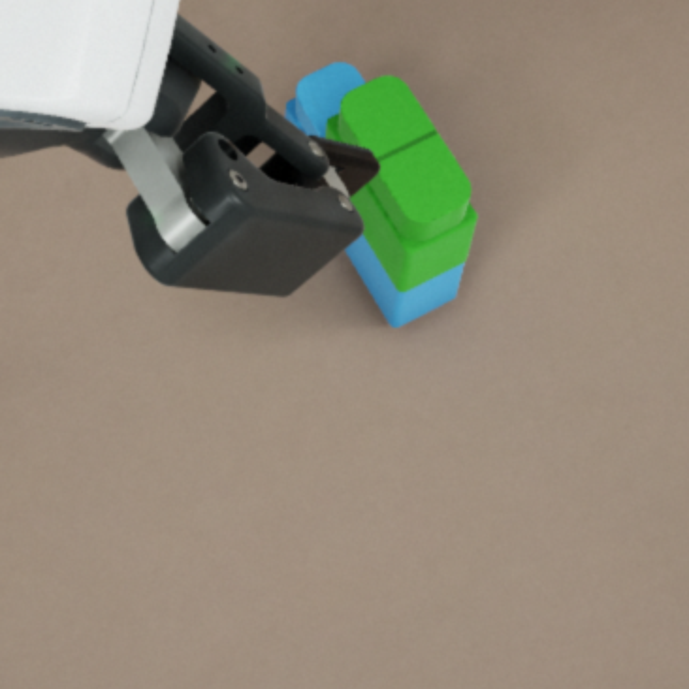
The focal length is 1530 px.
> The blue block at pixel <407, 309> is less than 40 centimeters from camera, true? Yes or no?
no
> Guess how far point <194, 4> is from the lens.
66.1 centimeters
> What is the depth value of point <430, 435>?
60.0 centimeters
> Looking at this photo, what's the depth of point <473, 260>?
62.5 centimeters
